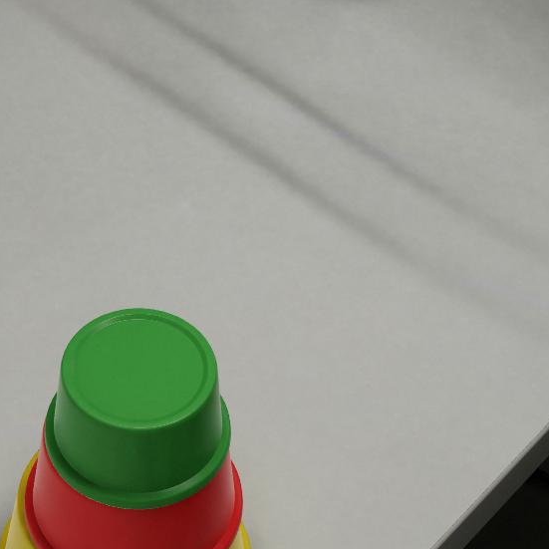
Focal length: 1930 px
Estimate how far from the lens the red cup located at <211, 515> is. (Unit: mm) Around 599 mm.
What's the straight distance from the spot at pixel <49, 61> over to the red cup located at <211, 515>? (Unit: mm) That's roughly 284 mm.
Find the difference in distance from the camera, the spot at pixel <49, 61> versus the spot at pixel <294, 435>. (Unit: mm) Something like 117 mm.
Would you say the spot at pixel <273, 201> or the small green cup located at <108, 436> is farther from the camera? The spot at pixel <273, 201> lies farther out.
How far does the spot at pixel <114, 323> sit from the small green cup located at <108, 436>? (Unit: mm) 39 mm or so.
